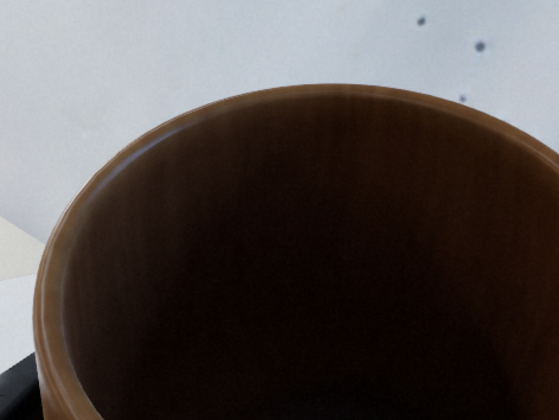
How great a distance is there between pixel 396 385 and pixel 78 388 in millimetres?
86

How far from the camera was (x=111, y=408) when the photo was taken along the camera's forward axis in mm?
114

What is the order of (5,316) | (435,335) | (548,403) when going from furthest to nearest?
(5,316) > (435,335) > (548,403)

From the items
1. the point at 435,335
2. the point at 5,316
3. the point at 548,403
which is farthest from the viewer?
the point at 5,316

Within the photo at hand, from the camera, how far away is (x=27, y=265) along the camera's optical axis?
1.083m

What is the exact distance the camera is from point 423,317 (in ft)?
0.437

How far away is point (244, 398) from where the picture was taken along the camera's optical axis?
142mm

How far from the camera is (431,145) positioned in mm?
104

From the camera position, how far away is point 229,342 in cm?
13.7

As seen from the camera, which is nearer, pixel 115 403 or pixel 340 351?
pixel 115 403

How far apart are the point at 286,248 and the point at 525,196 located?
4.4 cm

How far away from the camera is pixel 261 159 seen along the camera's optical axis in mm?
109

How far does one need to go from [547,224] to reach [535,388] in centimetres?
3.3

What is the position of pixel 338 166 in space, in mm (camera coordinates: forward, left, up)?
(113, -9, 7)

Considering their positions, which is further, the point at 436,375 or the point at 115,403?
the point at 436,375

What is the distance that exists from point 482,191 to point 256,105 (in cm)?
3.4

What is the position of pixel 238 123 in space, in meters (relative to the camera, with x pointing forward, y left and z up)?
(0.103, 0.006, 0.012)

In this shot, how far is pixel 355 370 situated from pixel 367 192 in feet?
0.143

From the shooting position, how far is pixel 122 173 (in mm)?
92

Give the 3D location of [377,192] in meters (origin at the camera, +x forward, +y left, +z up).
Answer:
(0.116, -0.015, 0.003)

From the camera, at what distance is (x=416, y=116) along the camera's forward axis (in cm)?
10.2

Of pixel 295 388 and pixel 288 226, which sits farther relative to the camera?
pixel 295 388
